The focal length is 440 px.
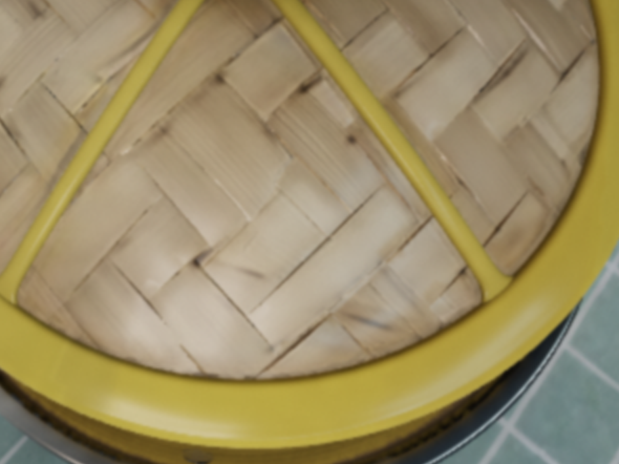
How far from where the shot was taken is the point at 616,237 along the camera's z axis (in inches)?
5.02

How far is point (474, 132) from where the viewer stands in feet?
0.369

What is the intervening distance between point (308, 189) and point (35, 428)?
0.401ft

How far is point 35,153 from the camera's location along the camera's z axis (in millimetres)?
84

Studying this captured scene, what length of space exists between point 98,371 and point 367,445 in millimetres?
105

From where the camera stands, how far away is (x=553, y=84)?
12.4 centimetres

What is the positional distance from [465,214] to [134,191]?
7.4 cm

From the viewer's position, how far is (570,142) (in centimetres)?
12.7

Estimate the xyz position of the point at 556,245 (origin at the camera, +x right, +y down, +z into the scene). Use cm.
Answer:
(5.0, 0.0, 12.2)

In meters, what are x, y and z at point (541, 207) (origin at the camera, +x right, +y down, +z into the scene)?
(0.048, -0.009, 0.123)

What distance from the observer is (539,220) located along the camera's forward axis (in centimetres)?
12.3

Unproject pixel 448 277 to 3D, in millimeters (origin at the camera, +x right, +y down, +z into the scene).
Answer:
(26, 8, 113)

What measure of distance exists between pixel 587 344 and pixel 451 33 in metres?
0.205

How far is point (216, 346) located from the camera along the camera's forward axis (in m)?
0.099

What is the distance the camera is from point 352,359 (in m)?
0.109

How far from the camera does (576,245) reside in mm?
124
